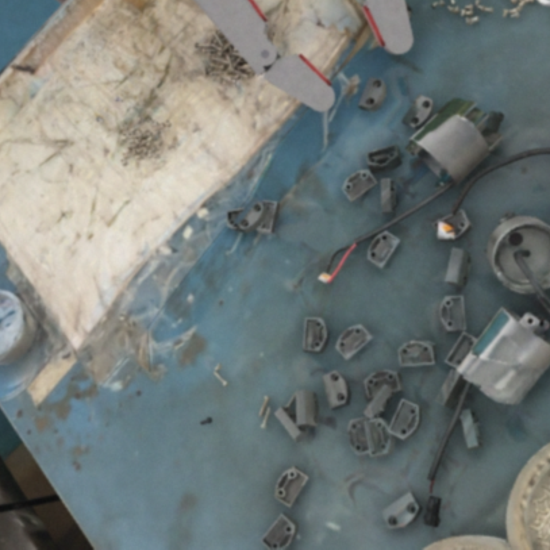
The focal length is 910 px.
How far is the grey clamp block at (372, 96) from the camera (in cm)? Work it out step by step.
Actual size ≈ 2.5 cm
Opposite edges: (368, 110), (379, 78)
Size in the image = sqrt((379 - 368)^2 + (110 - 78)^2) = 34 px
Distance from the camera = focal length * actual size / size in the image = 910 * 2.5 / 34 = 66.9 cm
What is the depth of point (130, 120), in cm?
74.7
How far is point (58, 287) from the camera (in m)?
0.71
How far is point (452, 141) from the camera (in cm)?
59.3
